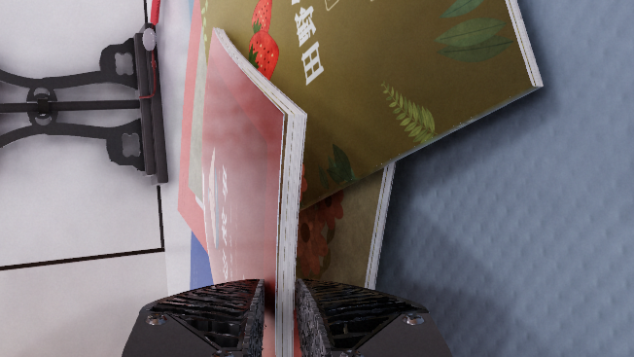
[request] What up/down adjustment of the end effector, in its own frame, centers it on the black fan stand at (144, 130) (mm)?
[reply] 11 mm up
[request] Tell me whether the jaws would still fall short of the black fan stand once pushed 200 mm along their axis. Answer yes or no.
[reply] yes
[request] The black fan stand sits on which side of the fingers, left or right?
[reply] left
